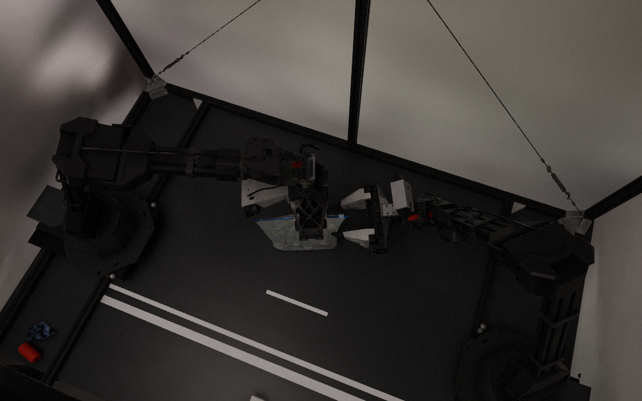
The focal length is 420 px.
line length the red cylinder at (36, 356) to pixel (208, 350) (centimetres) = 37
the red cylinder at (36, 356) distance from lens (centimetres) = 92
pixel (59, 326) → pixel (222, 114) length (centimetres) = 65
